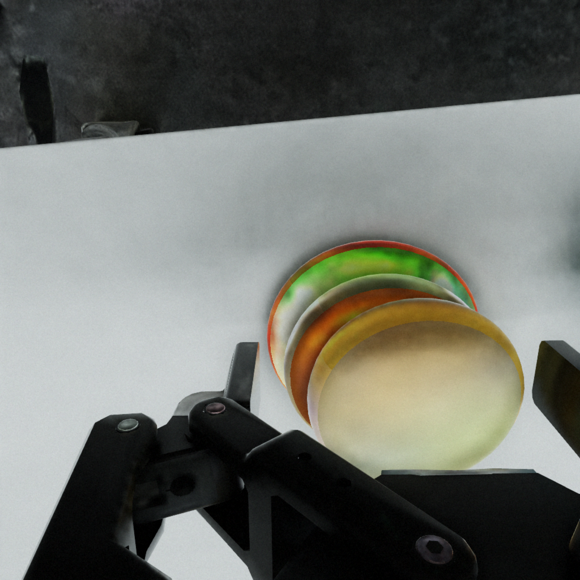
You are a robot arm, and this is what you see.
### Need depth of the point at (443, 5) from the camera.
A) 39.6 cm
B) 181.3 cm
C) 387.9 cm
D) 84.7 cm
D

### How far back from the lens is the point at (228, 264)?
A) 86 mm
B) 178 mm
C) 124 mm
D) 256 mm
B

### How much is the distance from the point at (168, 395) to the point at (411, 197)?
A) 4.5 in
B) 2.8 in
A

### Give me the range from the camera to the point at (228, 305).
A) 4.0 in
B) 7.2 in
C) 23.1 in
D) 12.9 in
B

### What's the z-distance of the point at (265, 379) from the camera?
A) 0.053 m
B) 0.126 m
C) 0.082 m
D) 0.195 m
D

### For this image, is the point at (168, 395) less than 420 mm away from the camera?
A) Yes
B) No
A

